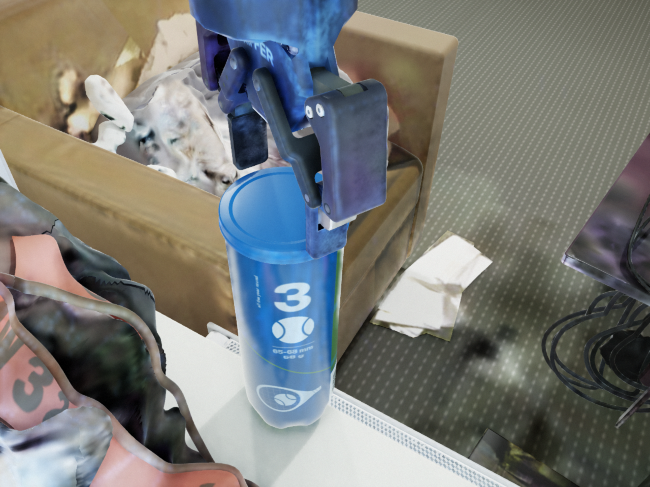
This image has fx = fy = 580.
> How far away does the paper at [427, 279] sit from the point where this was shot?
about 163.9 cm
> If I drew a straight line from the surface at [558, 375] to the paper at [427, 279], how long would it be?
about 73.8 cm
> Please report the distance between the lens and the surface at [649, 363].
about 78.3 cm
> What's the range from the camera to the surface at [558, 375]?
about 91.3 cm
> Depth reading at the surface at [94, 26]?
about 108.4 cm
> Distance of the surface at [210, 96] from the lens?
about 115.3 cm
> depth of the surface at [51, 169]
about 84.9 cm
> For my depth test, please say which of the surface at [261, 403] and the surface at [363, 228] is the farther object.
the surface at [363, 228]
